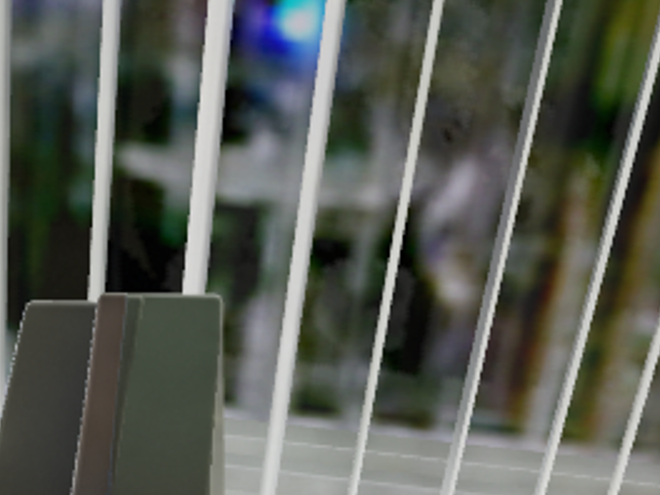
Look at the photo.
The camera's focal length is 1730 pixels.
Q1. is point (108, 481) closer than 2 in to the camera
A1. Nope.

Q2. Depth order question: does point (321, 143) come after point (161, 451) going away from the camera?
A2. Yep.

Q3. Between point (218, 61) and point (131, 421), what's closest to the camera? Reply in plain English.
A3. That would be point (131, 421).

Q4. Would you say point (151, 388) sits under 5 in away from the camera?
A4. Yep.

